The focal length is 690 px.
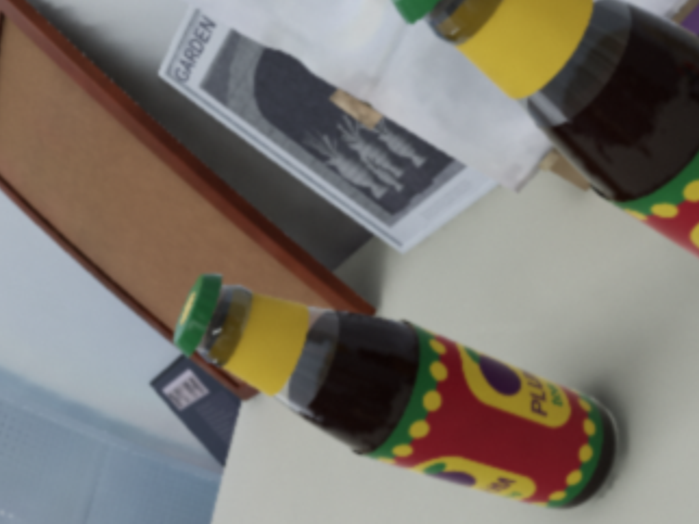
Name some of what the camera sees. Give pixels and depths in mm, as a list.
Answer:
- plum tea bottle [587,75]: 142 mm
- brown framed cork board [176,201]: 566 mm

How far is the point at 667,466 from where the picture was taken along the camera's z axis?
0.236 m

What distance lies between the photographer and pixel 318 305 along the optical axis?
22.55 inches

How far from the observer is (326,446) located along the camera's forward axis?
532 millimetres

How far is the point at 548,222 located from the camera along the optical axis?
1.249 ft

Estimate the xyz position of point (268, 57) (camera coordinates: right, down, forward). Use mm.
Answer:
(-56, -135, 443)

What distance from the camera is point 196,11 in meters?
0.432

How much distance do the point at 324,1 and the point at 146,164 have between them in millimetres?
290

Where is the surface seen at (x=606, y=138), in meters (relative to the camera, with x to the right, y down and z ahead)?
(0.059, -0.028, 0.150)

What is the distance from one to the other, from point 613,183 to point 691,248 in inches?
1.48

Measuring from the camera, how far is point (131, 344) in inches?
43.92

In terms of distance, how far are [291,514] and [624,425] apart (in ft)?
1.136

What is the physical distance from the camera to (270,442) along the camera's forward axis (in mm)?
657

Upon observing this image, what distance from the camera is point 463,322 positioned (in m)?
0.422

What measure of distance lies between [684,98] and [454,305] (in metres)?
0.307
